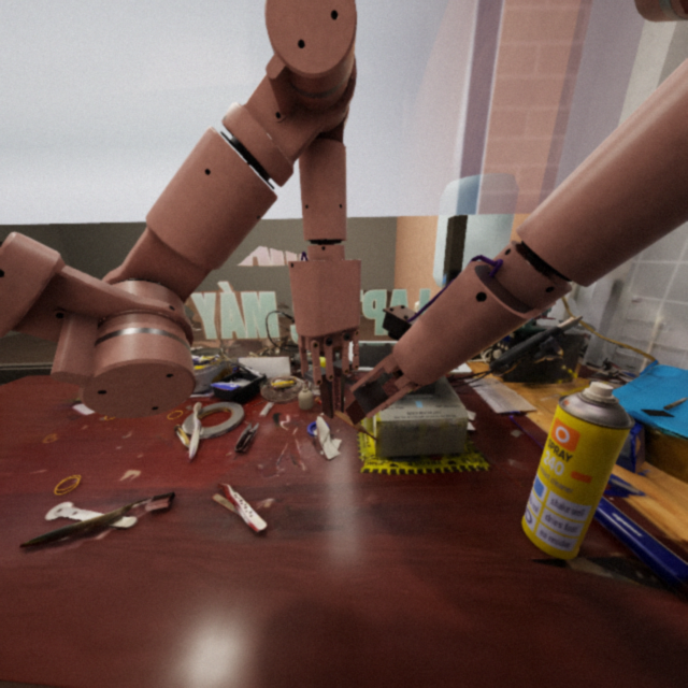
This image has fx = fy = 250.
What is the depth value of the spot at (530, 393) (inches)? Answer: 27.4 in
What is the depth value of the light grey sheet at (495, 392) (inches)? Answer: 27.1 in
What is the depth value of the yellow black flat sheet at (455, 462) (inches)? Answer: 18.8 in
What is the depth value of the dark curved tapered handle at (158, 501) (inches)? Answer: 15.6 in
What is the depth value of the yellow spray can at (557, 528) (inches)? Answer: 12.4 in
What is the depth value of the spot at (30, 431) (inches)? Answer: 23.5 in
